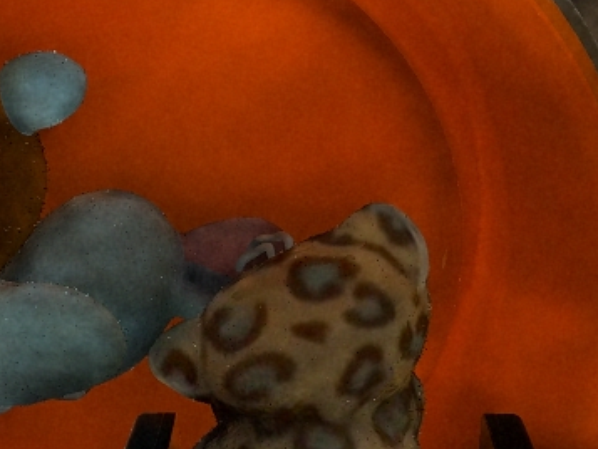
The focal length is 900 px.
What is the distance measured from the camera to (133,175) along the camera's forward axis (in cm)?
15.9

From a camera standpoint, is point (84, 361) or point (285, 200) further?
point (285, 200)

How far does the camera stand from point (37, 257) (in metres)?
0.140

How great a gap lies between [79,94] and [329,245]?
0.044 m

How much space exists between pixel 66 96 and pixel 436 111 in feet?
0.223

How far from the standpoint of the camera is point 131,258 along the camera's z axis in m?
0.142

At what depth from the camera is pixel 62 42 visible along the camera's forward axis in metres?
0.148

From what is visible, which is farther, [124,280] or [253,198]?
[253,198]

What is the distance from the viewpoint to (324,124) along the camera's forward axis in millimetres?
163

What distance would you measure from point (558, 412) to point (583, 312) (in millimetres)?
20

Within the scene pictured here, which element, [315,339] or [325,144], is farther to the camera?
[325,144]

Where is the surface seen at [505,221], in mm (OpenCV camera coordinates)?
(36, 0, 155)

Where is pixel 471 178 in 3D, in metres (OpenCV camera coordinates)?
(0.031, -0.008, 0.160)

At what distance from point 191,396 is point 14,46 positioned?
64mm

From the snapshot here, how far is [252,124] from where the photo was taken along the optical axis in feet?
0.526

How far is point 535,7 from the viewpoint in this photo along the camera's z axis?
12.1 cm

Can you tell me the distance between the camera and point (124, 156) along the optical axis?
0.517 feet

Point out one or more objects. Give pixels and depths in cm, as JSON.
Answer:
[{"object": "leopard print plush toy", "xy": [299, 394], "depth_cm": 13.2}]
